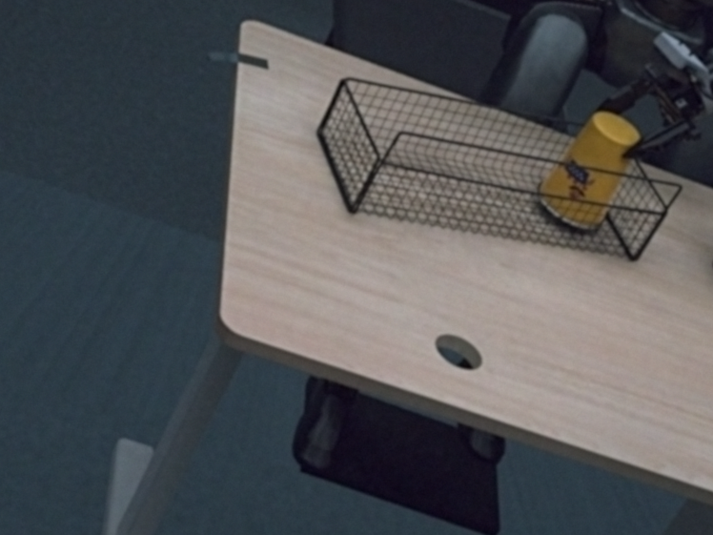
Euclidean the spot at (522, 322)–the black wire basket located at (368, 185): 0.21 meters.
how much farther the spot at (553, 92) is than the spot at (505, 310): 0.40 meters.
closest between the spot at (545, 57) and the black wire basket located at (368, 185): The black wire basket located at (368, 185).
